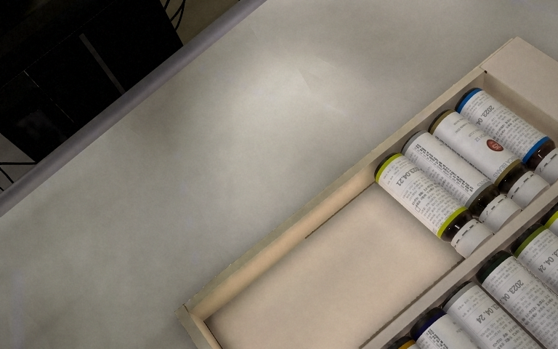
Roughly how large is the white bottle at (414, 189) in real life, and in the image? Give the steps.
Real size ≈ 6.3 cm
Edge pixels: (382, 160), (459, 229)
Size in the image = √((459 - 382)² + (229 - 160)²) = 103 px
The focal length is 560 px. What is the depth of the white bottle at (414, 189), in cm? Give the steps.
Depth = focal length × real size / size in the image = 560 × 6.3 / 103 = 34.3 cm
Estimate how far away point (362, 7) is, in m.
0.450
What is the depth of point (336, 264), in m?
0.352
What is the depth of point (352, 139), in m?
0.394
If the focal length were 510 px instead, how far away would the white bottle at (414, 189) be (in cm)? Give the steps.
Depth = focal length × real size / size in the image = 510 × 6.3 / 103 = 31.2 cm
